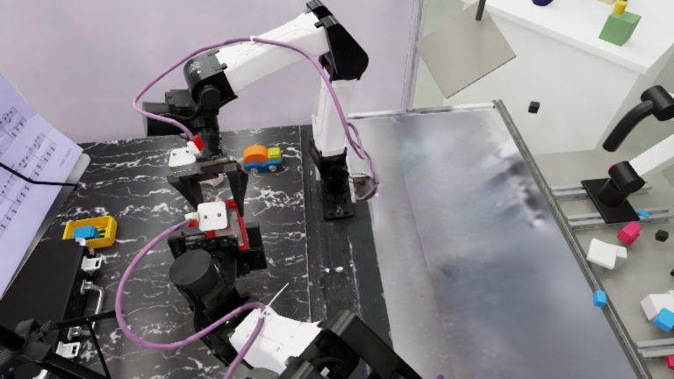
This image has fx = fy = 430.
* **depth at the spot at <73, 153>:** 53.3 cm
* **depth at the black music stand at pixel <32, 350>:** 53.5 cm
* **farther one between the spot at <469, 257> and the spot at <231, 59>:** the spot at <469, 257>
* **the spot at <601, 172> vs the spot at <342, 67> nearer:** the spot at <342, 67>
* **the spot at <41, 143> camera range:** 50.0 cm
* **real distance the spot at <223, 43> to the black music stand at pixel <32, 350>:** 52.1 cm
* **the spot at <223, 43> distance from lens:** 72.0 cm
